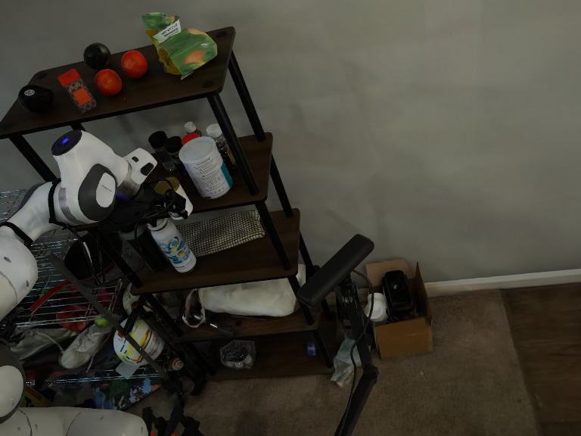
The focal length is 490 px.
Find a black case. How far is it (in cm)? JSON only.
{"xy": [402, 302], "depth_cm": 192.0}
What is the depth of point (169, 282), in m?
1.685
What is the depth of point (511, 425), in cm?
178.4
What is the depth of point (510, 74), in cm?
143.9
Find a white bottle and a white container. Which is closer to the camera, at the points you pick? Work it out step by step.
White bottle: at (175, 244), depth ≈ 158.7 cm
White container: at (213, 185), depth ≈ 134.1 cm
Compare the depths: 134.1 < 158.7
Closer to the camera: white container
